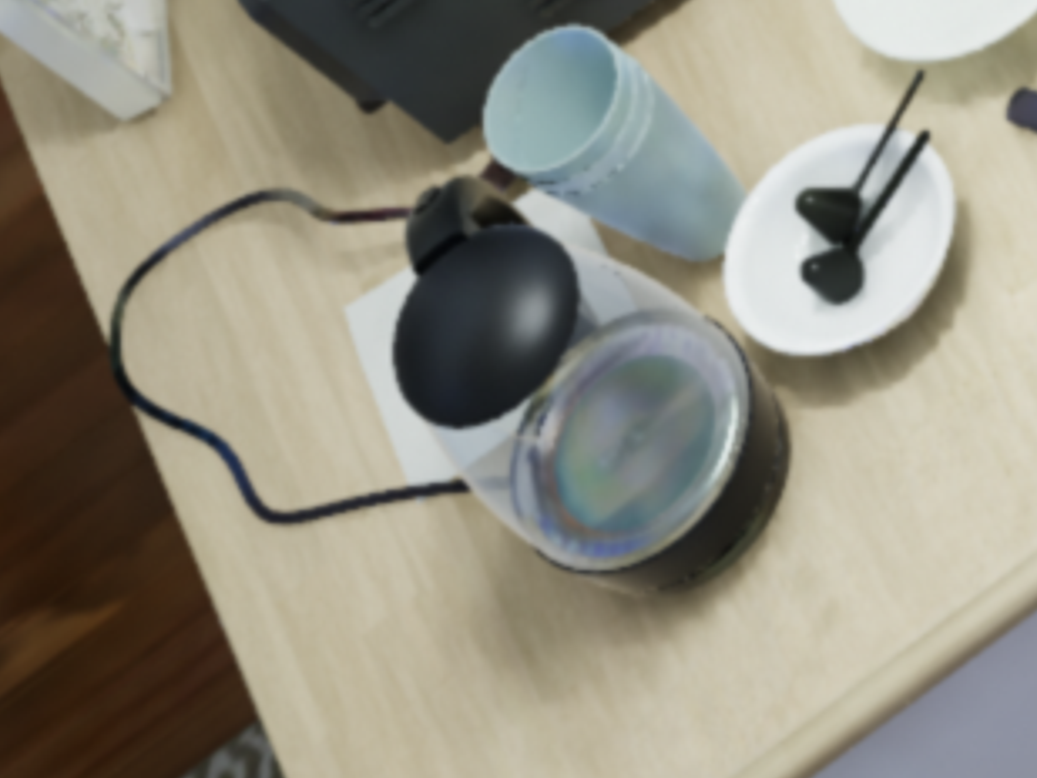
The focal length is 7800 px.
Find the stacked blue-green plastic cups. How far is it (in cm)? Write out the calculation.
Pixel: (682, 165)
Endpoints: (619, 231), (697, 128)
Size in pixels = sqrt((697 - 619)^2 + (231 - 128)^2) = 129 px
Physical size ≈ 7.1 cm
Distance from the camera = focal length * physical size / size in pixels = 7800 * 7.1 / 129 = 429.3 cm
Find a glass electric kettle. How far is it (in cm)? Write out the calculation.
Pixel: (622, 430)
Endpoints: (409, 293), (749, 519)
Size in pixels = sqrt((749 - 409)^2 + (519 - 293)^2) = 408 px
Physical size ≈ 22.8 cm
Distance from the camera = focal length * physical size / size in pixels = 7800 * 22.8 / 408 = 435.9 cm
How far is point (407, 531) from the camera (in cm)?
437.8
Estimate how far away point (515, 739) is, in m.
4.269
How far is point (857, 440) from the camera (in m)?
4.245
